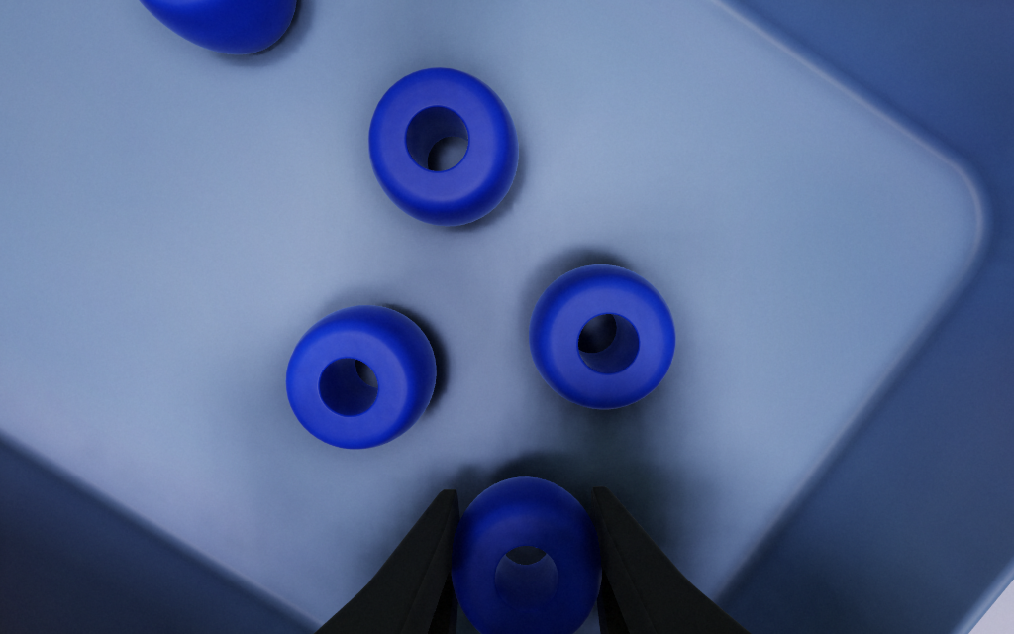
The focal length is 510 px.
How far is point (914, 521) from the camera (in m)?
0.093
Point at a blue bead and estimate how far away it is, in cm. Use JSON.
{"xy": [490, 602], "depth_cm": 8.6}
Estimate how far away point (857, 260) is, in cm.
11.0
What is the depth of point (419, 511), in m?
0.118
